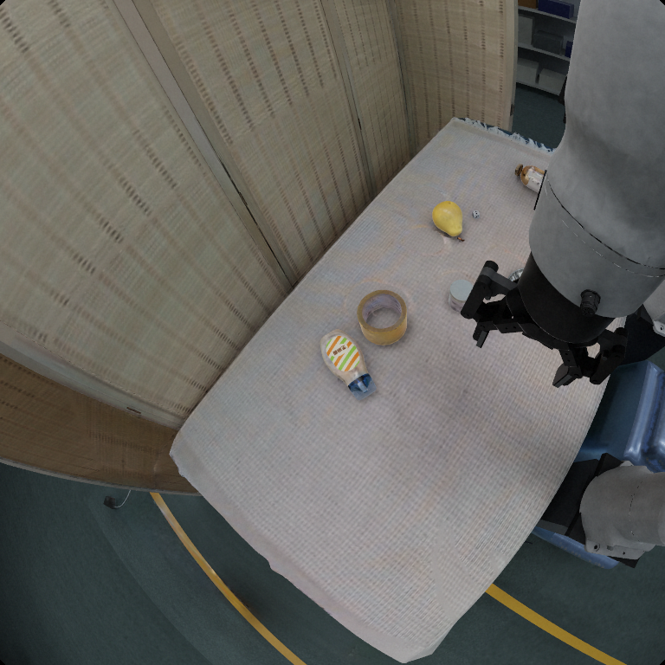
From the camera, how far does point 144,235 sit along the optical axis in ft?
1.531

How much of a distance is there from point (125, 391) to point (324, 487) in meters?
0.428

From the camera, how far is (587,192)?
3.77 inches

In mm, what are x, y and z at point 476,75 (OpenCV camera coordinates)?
(512, -912, 805)

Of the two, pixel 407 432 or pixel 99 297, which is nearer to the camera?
pixel 99 297

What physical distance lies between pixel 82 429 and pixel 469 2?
5.244 feet

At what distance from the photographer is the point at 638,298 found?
109 millimetres

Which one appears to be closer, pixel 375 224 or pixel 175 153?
pixel 175 153

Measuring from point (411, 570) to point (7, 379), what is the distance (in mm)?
770

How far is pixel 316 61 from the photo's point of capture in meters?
0.575

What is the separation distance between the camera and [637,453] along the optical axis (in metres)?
0.432

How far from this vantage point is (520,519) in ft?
1.409

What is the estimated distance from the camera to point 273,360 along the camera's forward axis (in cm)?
67.5

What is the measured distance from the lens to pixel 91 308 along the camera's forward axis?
0.426 metres

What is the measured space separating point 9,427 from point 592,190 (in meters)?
0.894

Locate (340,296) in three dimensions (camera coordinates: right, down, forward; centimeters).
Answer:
(1.8, -7.9, 70.5)

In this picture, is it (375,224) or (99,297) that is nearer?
(99,297)
